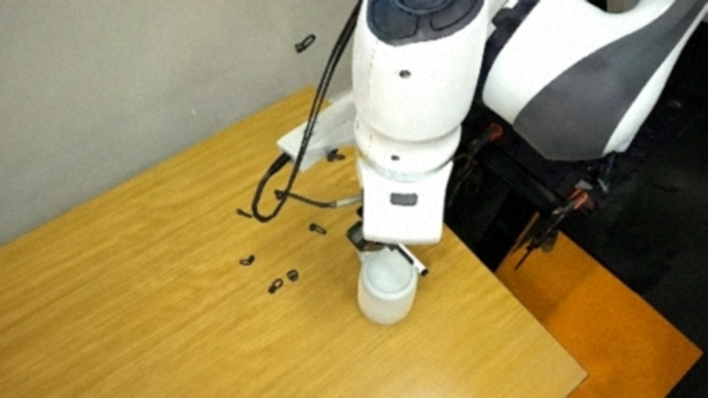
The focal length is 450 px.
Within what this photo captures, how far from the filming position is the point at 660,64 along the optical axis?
275 millimetres

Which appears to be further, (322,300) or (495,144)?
(495,144)

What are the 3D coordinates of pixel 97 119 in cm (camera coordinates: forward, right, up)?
(89.1, -51.2, 15.9)

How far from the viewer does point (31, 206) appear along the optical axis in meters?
0.935

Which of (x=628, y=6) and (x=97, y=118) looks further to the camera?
(x=97, y=118)

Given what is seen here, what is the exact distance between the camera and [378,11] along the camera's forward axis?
10.33 inches

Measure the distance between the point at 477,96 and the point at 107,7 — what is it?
70.6 centimetres

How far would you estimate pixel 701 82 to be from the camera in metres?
1.035

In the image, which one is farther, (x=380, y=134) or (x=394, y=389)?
(x=394, y=389)

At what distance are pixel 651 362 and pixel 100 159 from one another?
1690 mm

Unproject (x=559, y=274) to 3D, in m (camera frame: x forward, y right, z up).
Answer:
(1.590, 0.731, -0.268)

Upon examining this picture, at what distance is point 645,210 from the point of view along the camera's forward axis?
33.82 inches

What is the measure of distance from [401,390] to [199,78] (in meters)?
0.751

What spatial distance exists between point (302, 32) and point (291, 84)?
5.84 inches

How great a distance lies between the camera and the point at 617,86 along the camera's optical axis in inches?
10.62

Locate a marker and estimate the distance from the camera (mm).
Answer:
(414, 260), 548 mm

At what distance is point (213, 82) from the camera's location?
3.300ft

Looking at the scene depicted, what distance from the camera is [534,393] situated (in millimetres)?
663
